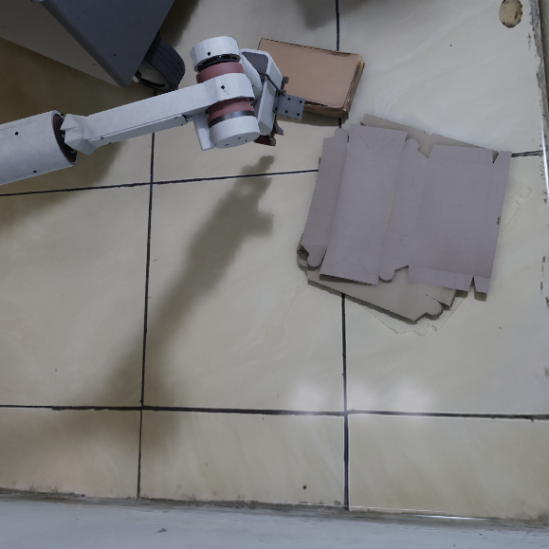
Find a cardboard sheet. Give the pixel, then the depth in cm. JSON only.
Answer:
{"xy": [460, 187], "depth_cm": 84.1}

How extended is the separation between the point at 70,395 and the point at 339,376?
0.475 m

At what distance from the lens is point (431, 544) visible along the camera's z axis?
66.6cm

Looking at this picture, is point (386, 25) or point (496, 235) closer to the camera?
point (496, 235)

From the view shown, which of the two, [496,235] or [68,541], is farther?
[496,235]

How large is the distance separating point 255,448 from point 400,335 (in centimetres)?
29.3

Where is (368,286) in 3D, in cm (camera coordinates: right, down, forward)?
(14.9, 2.0, 85.2)

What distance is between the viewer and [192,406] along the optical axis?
34.99 inches

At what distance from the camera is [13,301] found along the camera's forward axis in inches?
39.21

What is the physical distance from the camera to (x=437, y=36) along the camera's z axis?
2.995ft

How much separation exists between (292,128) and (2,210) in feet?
1.923

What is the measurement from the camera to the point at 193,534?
0.703 meters

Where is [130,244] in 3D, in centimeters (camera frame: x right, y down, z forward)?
(-26.1, -5.5, 96.6)

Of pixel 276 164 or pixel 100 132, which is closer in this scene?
pixel 100 132

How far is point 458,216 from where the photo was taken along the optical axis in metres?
0.833

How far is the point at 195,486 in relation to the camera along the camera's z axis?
864 mm

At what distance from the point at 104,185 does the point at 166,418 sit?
44.4cm

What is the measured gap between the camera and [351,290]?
2.810 feet
